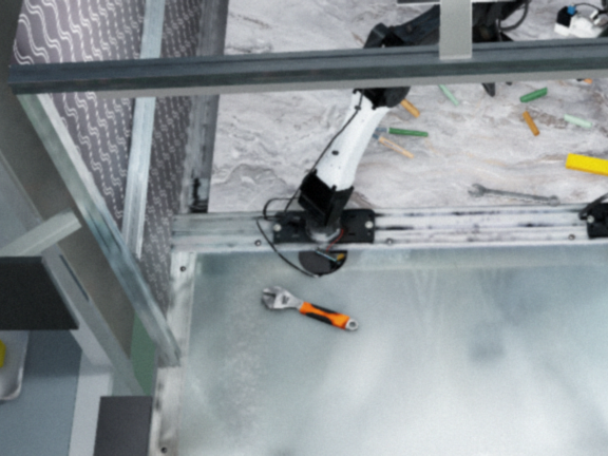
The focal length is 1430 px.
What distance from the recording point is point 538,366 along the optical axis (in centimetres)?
262.0

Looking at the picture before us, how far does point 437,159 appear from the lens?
2865 millimetres

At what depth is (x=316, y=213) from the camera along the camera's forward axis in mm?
2745

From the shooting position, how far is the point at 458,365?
264.3 cm

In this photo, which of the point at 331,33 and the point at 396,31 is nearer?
the point at 396,31

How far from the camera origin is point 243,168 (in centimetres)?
292.0

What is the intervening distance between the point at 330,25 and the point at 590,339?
898 millimetres

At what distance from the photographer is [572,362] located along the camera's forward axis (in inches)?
102.93

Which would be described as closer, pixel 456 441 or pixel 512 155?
pixel 456 441

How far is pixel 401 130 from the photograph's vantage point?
2896 mm

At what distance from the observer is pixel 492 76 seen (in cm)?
189.3

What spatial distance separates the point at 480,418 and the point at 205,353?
0.536m

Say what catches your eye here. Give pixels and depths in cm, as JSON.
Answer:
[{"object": "yellow block", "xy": [584, 166], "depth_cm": 279.5}, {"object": "orange handled adjustable wrench", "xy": [286, 298], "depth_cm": 274.6}, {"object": "grey spanner", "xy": [516, 195], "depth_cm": 279.4}]

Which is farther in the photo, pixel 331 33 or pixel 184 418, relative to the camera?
pixel 331 33

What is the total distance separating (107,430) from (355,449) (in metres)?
0.471

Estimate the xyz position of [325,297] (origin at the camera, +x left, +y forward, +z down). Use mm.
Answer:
(-42, 2749, 133)

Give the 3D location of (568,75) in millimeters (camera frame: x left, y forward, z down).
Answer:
(-347, 1883, -200)

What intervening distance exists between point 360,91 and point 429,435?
2.083 feet
